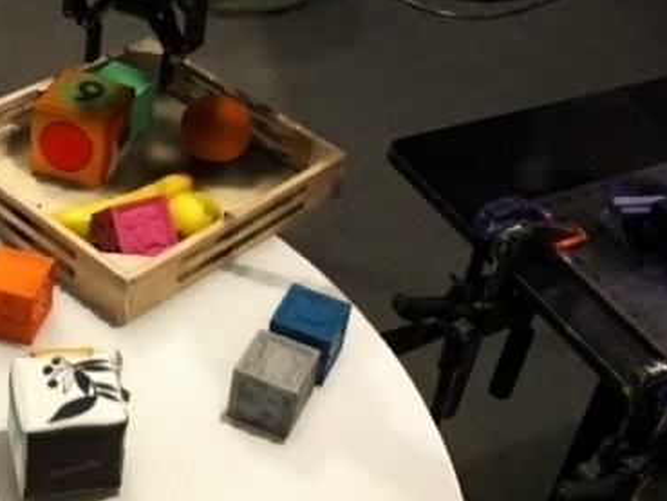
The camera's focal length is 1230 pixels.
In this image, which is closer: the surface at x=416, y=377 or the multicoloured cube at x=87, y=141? multicoloured cube at x=87, y=141
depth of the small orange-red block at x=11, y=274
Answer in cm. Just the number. 99.8
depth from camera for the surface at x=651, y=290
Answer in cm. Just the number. 110.8
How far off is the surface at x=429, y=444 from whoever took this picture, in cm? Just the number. 100.3
